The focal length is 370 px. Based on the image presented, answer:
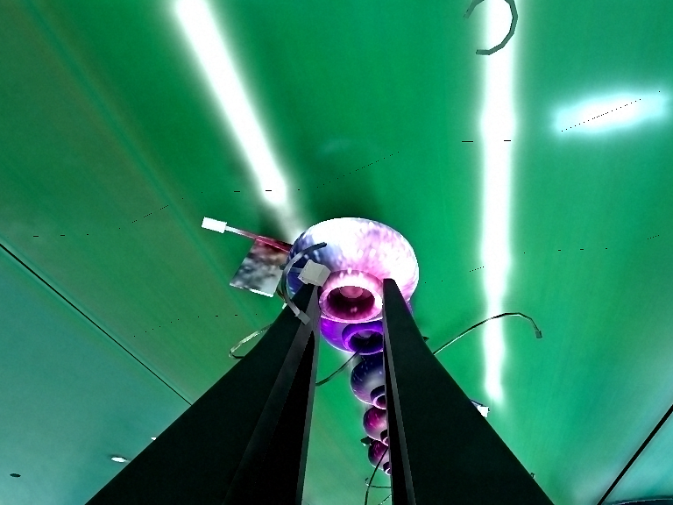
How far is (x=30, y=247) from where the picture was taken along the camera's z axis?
14.9 cm

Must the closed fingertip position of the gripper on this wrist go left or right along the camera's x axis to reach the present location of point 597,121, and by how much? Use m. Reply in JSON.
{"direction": "right", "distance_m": 0.078}

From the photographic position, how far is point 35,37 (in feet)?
0.33

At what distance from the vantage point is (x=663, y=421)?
0.852 ft

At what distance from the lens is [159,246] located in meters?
0.15

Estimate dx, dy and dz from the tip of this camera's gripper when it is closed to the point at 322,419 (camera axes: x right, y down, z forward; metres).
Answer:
(-0.013, 0.099, 0.134)

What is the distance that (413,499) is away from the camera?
0.160 feet

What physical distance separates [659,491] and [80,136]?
1.977 ft

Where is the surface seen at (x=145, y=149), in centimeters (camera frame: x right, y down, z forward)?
(-5.8, -3.2, 12.1)

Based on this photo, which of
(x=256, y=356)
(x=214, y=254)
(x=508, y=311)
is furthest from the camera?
(x=508, y=311)

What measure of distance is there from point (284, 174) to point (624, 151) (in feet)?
0.38

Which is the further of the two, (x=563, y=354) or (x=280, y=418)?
(x=563, y=354)

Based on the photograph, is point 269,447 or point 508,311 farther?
point 508,311

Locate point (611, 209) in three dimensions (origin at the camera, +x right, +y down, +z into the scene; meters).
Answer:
(0.106, -0.017, 0.131)

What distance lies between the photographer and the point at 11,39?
4.01 inches

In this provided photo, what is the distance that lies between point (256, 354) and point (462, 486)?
0.04 metres

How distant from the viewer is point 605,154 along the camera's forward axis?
4.59 inches

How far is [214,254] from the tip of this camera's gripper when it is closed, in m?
0.07

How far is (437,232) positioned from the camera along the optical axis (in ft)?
0.46

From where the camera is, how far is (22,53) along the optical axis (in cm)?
10.4

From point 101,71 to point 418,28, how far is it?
86 mm

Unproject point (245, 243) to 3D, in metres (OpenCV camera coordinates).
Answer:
(-0.034, -0.004, 0.146)

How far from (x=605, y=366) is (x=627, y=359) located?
0.01 meters

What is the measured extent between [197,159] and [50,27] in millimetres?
44

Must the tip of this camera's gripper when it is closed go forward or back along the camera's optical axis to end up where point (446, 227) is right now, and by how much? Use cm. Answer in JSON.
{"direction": "forward", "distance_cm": 2.6}

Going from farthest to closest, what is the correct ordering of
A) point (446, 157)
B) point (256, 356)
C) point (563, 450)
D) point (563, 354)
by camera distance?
point (563, 450) > point (563, 354) > point (446, 157) > point (256, 356)

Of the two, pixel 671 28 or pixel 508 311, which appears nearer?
pixel 671 28
